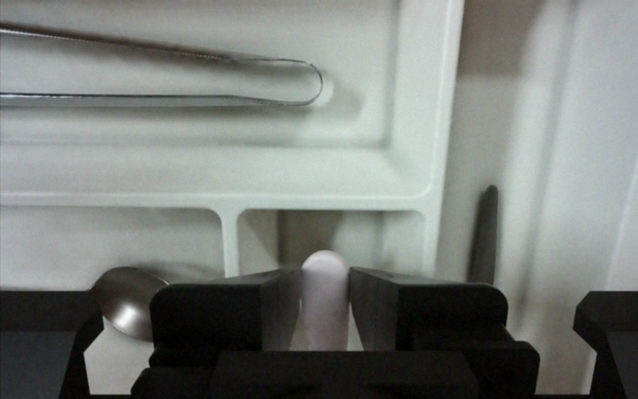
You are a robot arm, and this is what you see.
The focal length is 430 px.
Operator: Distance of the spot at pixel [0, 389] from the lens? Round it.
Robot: 0.08 metres
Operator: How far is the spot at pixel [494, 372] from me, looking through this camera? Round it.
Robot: 0.10 metres
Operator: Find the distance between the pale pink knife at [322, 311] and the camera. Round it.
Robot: 0.18 metres
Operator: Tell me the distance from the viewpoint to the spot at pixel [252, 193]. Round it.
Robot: 0.17 metres
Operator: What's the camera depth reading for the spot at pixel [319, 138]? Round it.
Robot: 0.21 metres
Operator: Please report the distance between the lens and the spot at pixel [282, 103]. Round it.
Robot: 0.19 metres
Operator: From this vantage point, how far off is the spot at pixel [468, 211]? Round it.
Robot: 0.22 metres
